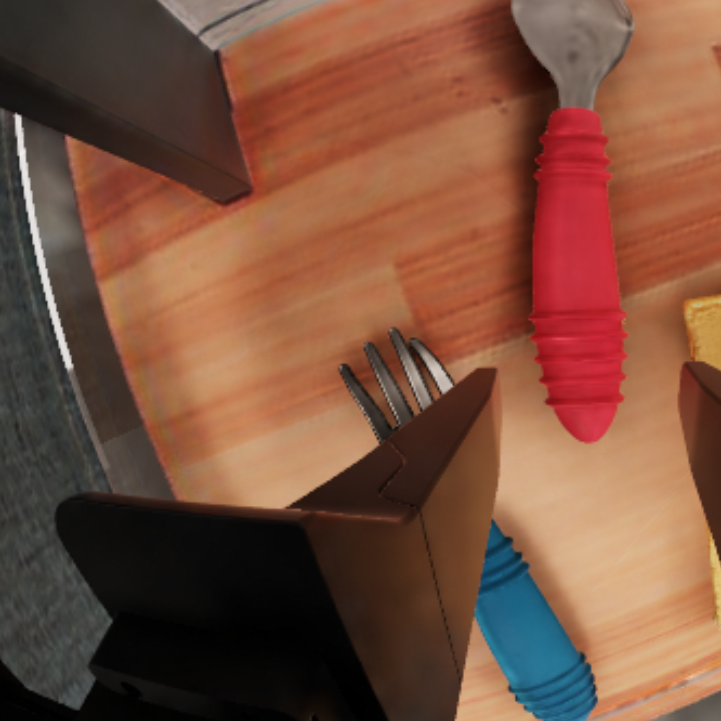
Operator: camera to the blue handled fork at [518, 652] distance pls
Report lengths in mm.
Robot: It's 140 mm away.
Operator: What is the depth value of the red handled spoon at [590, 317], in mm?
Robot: Roughly 129 mm from the viewpoint.
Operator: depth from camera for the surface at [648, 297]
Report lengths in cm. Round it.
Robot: The surface at [648, 297] sits about 14 cm away.
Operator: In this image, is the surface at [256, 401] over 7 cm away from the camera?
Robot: Yep.
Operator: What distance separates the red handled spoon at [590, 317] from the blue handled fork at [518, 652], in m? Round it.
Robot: It's about 0.09 m.
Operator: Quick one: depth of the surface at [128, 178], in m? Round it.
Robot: Around 0.17 m.
